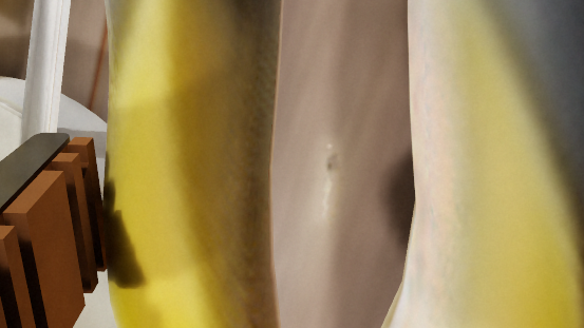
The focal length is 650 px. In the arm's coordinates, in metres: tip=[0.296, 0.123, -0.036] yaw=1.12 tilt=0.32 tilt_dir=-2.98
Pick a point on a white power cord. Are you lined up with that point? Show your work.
White power cord: pixel (43, 68)
Where the gripper would land: (399, 135)
Gap right in the picture ≈ -0.062 m
Gap up in the picture ≈ 0.012 m
Picture right, in the arm's axes = (cos(yaw), sin(yaw)) = (cos(1.12), sin(1.12)) = (0.436, 0.900)
Picture up, in the arm's axes = (-sin(yaw), cos(yaw)) = (-0.900, 0.436)
Move = gap right × picture right + gap up × picture up = -0.062 × (0.436, 0.900) + 0.012 × (-0.900, 0.436) = (-0.038, -0.051) m
New position = tip + move = (0.296, 0.123) + (-0.038, -0.051) = (0.258, 0.072) m
Length of the move = √((-0.038)² + (-0.051)²) = 0.064 m
Lined up (within 0.02 m)? 0.064 ≥ 0.02, so no
